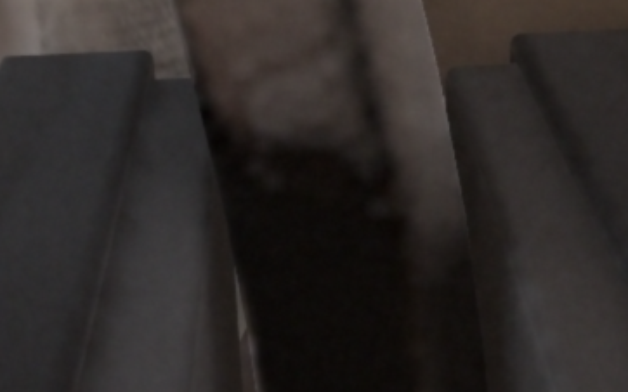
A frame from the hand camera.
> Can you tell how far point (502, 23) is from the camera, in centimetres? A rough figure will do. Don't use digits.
ten centimetres
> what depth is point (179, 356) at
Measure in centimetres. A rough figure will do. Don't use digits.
four centimetres
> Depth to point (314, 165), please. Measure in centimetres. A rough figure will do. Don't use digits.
five centimetres
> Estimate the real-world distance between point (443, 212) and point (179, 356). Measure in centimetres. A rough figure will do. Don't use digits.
one centimetre
